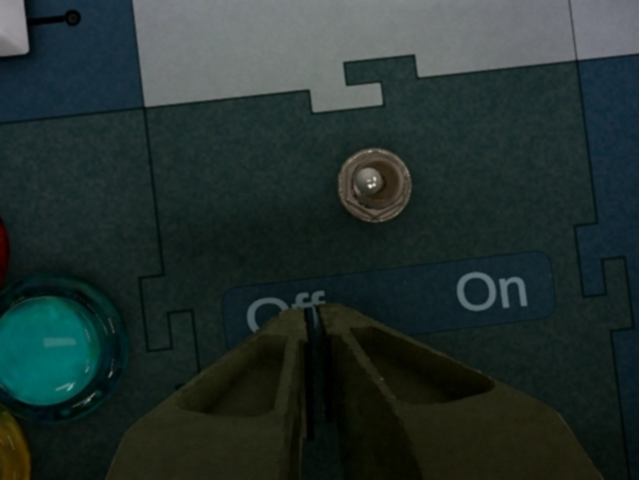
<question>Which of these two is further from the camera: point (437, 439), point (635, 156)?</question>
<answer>Point (635, 156).</answer>
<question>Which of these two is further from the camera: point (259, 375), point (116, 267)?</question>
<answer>Point (116, 267).</answer>
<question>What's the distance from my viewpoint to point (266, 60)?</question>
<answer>0.159 metres.</answer>
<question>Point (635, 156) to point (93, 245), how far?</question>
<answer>0.126 metres.</answer>
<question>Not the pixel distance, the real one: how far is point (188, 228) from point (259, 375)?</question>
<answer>0.051 metres.</answer>
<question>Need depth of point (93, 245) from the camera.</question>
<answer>0.157 metres.</answer>
